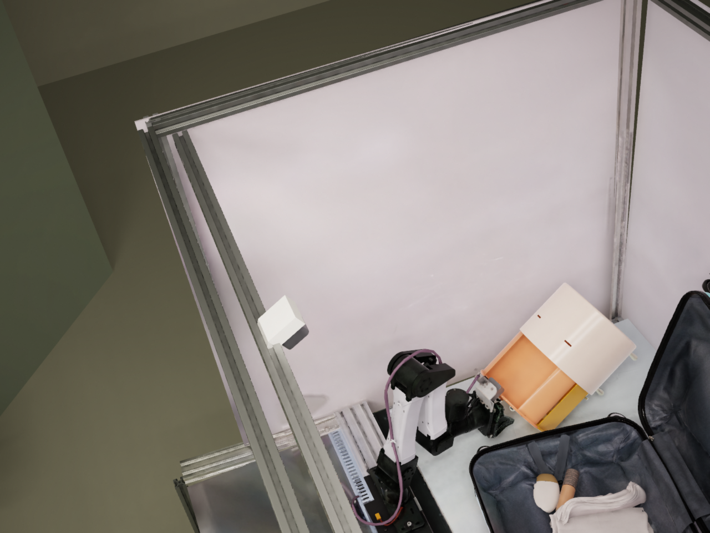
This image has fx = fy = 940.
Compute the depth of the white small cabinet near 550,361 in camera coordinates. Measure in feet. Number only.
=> 7.6
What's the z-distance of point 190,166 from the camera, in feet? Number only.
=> 5.6
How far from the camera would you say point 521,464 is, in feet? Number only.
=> 7.3
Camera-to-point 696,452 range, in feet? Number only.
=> 6.9
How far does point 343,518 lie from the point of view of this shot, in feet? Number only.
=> 3.7
